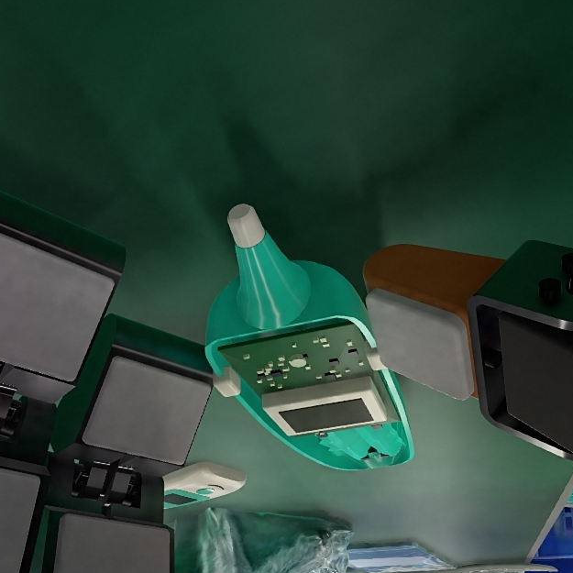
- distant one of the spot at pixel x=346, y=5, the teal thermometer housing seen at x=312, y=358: the teal thermometer housing seen at x=312, y=358
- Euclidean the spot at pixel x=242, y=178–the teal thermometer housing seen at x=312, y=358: 4.7 centimeters
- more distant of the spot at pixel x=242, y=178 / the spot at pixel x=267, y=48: the spot at pixel x=242, y=178
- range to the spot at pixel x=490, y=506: 43.9 centimeters
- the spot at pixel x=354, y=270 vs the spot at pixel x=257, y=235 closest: the spot at pixel x=257, y=235
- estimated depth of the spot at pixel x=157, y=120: 13.5 centimeters
